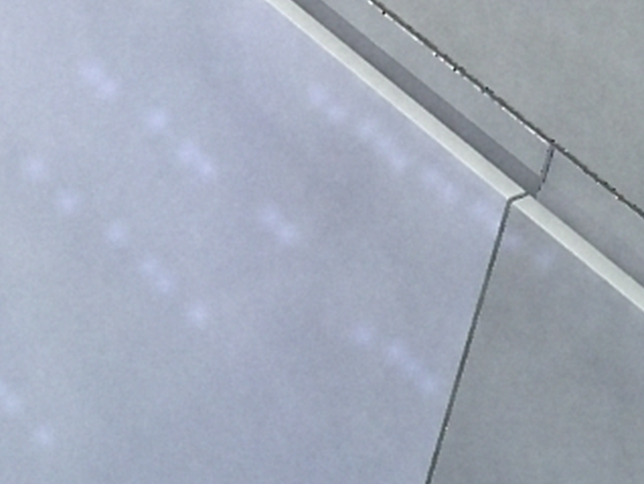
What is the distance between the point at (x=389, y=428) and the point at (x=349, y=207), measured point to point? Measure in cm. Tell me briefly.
I get 10 cm.
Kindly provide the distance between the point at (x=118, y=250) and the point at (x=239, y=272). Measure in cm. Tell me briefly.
Best guess: 10 cm.
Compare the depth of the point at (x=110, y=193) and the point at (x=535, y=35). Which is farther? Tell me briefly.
It would be the point at (x=110, y=193).
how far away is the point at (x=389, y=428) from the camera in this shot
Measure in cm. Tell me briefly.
122 cm or so.
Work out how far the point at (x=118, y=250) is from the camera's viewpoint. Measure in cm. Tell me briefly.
The point at (x=118, y=250) sits about 134 cm away.
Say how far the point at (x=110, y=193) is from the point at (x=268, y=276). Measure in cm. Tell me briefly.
Looks like 12 cm.
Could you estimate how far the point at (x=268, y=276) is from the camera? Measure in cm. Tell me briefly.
It's 125 cm away.
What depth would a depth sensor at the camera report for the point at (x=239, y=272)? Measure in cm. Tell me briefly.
That's 127 cm.
